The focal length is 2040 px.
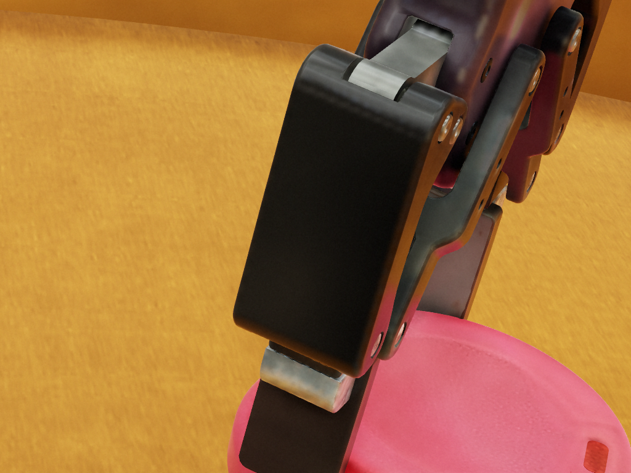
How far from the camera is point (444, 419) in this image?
18.02 inches

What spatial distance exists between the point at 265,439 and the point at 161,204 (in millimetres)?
367

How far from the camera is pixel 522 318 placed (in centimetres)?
77.5

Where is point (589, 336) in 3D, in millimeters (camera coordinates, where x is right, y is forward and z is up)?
(104, 777, -38)

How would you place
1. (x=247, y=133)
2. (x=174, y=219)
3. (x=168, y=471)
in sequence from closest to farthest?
(x=168, y=471), (x=174, y=219), (x=247, y=133)

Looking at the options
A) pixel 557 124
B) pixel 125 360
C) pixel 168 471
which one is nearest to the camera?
pixel 557 124

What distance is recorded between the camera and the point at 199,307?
0.727m

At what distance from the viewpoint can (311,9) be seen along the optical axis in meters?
0.935

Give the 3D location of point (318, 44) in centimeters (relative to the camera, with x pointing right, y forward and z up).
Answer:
(0.1, 94.4, 8.9)

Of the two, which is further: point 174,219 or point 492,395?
point 174,219

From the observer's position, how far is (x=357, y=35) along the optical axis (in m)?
0.946

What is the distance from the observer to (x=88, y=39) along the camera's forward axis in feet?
2.942

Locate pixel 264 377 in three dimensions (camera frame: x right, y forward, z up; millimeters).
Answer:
(-10, 406, -28)

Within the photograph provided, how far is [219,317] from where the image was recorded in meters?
0.724

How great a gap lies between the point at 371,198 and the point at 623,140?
604 millimetres

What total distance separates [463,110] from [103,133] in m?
0.467

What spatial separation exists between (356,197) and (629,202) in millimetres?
543

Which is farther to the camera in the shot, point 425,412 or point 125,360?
point 125,360

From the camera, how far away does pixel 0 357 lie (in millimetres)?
677

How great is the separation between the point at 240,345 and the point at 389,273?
0.344 m

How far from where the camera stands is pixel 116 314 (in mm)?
712

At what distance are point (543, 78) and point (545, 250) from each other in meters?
0.399
